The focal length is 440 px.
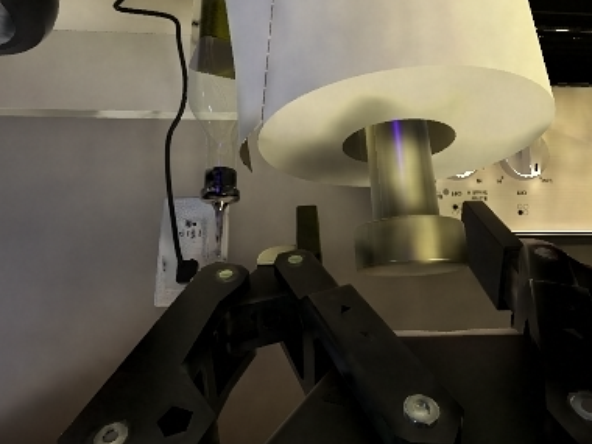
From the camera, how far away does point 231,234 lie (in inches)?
20.53

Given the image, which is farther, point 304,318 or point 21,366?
point 21,366

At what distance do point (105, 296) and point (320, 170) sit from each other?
394 millimetres

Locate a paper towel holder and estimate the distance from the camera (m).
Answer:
(408,243), 0.129 m

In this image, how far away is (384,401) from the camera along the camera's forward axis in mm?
73

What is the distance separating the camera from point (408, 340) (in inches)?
3.75

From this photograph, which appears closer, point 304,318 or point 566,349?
point 566,349

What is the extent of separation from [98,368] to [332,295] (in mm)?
454

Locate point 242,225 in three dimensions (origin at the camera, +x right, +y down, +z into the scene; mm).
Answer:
(-63, 0, 525)

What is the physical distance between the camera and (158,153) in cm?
53.5

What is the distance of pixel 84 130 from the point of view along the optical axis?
534mm

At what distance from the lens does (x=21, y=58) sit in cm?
50.8

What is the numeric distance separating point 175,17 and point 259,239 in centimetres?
28.1

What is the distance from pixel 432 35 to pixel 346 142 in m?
0.063

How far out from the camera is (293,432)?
0.077 metres

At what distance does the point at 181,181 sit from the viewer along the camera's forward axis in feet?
1.740

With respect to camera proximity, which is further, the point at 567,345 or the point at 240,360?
the point at 240,360

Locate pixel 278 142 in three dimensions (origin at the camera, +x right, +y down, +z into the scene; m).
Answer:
(-0.006, -0.029, 0.151)
